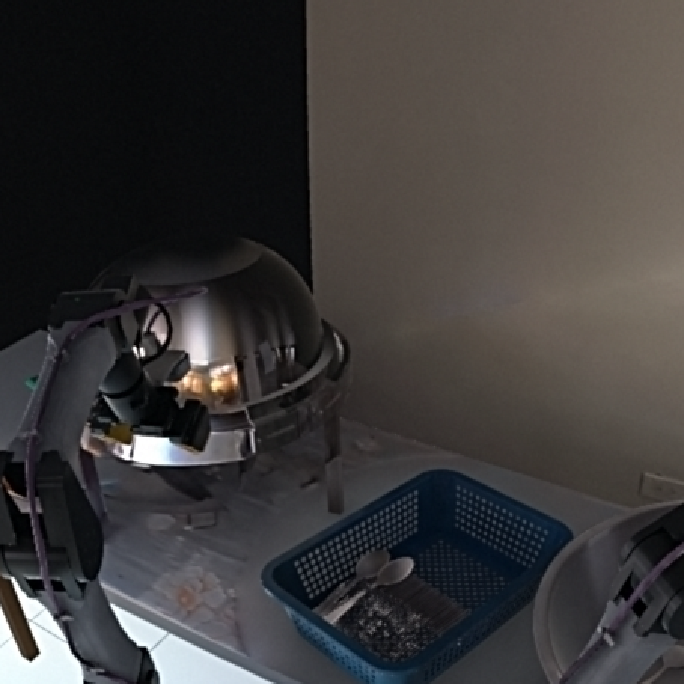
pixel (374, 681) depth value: 38.0 in.
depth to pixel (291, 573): 43.5 in.
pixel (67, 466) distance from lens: 25.7 in.
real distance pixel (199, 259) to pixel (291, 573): 18.8 in.
